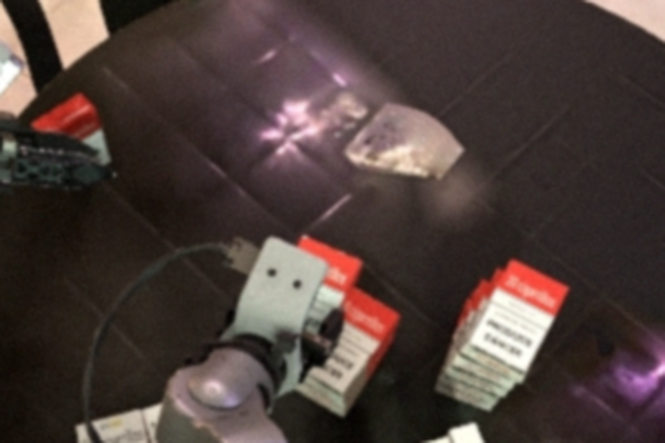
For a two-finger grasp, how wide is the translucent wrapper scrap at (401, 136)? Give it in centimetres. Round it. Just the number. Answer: 10
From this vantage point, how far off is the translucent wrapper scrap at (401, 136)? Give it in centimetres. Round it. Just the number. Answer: 94
